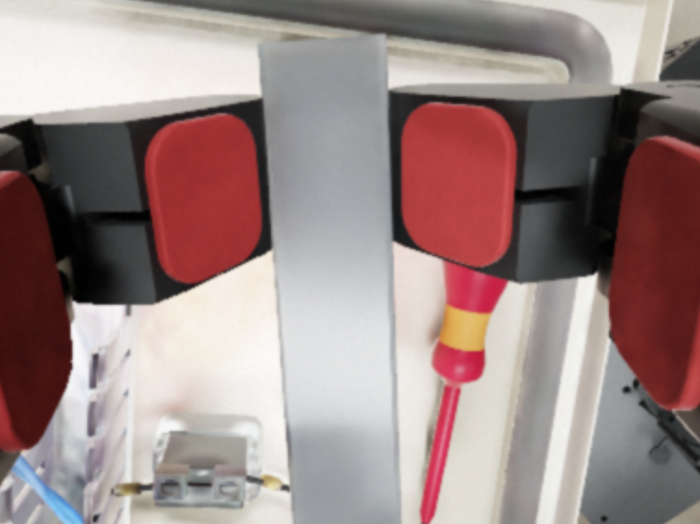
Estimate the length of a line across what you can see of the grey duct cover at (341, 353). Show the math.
Physical size ≈ 3.0 cm
Opposite edges: (280, 358), (395, 349)
Size in pixels = √((395 − 280)² + (358 − 349)²) = 115 px
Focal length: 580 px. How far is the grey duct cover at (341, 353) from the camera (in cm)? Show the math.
Distance from the camera = focal length × physical size ÷ size in pixels = 580 × 3.0 ÷ 115 = 15.1 cm
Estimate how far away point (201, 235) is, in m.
0.124
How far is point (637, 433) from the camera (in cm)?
81.2
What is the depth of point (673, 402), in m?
0.074
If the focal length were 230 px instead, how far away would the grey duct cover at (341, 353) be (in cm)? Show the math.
Distance from the camera = focal length × physical size ÷ size in pixels = 230 × 3.0 ÷ 115 = 6.0 cm
